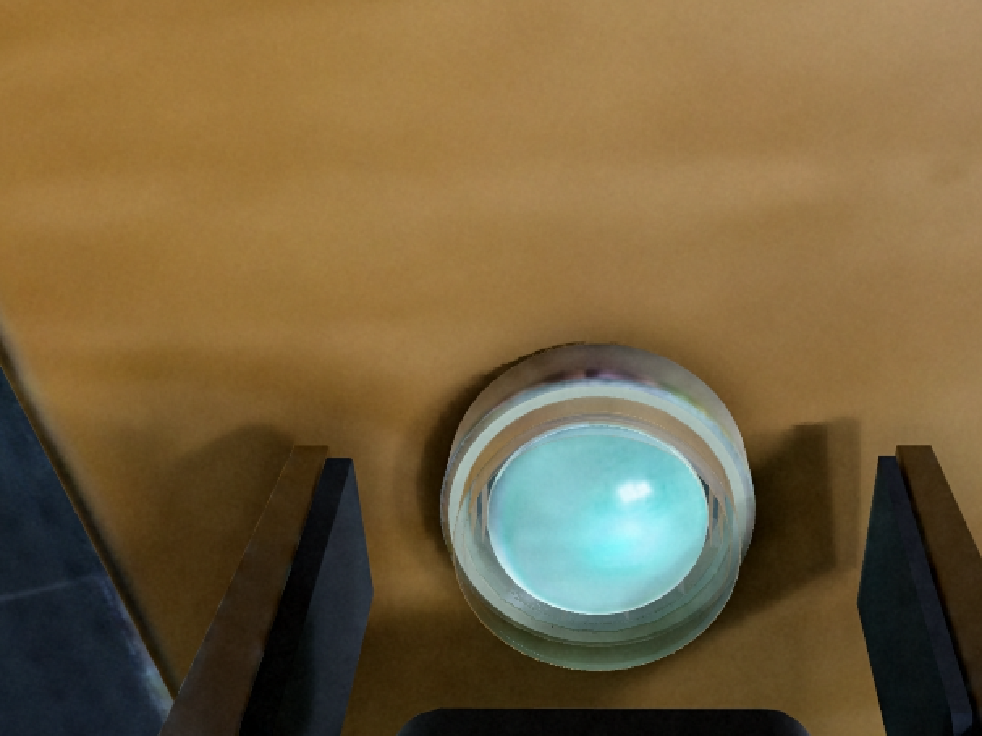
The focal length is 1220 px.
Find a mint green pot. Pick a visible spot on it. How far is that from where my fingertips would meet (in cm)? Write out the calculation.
Where the fingertips would meet: pixel (613, 526), depth ≈ 15.1 cm
Mint green pot: pixel (656, 529), depth ≈ 14.6 cm
Ahead = object depth - fingertip depth = 14.6 - 15.1 = -0.5 cm
Right of the fingertips ≈ 0.5 cm
Down from the fingertips ≈ 0.0 cm
Distance = sqrt(ahead^2 + right^2 + down^2) = sqrt((-0.5)^2 + 0.5^2 + 0.0^2) = 0.7 cm
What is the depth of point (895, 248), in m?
0.150
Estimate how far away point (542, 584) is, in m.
0.150
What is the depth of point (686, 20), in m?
0.138
